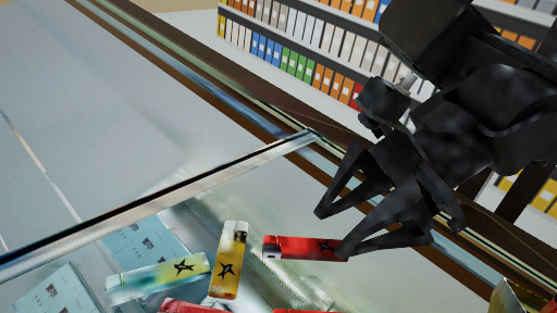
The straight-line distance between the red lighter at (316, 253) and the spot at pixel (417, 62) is 25.2 centimetres.
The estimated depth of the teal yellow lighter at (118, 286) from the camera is 28.4 centimetres.
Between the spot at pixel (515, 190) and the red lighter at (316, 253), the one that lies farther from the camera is the spot at pixel (515, 190).
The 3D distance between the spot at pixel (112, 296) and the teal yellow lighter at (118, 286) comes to 1.0 centimetres.
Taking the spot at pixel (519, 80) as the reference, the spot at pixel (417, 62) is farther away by 14.6 centimetres.
